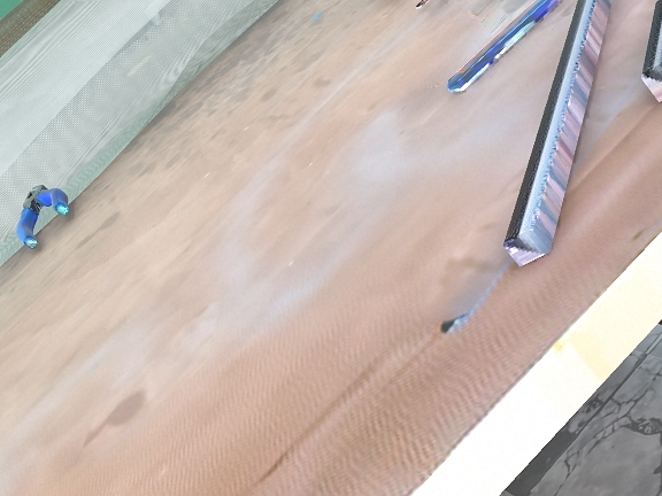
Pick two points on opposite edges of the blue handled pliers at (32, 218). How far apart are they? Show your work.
Physical size ≈ 5.6 cm
Opposite edges: (17, 235), (60, 189)
Size in the image = √((60 − 17)² + (235 − 189)²) = 63 px
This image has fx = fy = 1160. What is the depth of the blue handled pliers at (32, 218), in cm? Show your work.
Depth = focal length × physical size ÷ size in the image = 1160 × 5.6 ÷ 63 = 103.1 cm
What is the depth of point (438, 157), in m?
0.49
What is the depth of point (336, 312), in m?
0.43
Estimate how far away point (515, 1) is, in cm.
59.7
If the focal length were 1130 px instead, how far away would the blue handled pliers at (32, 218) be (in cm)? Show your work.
Depth = focal length × physical size ÷ size in the image = 1130 × 5.6 ÷ 63 = 100.4 cm
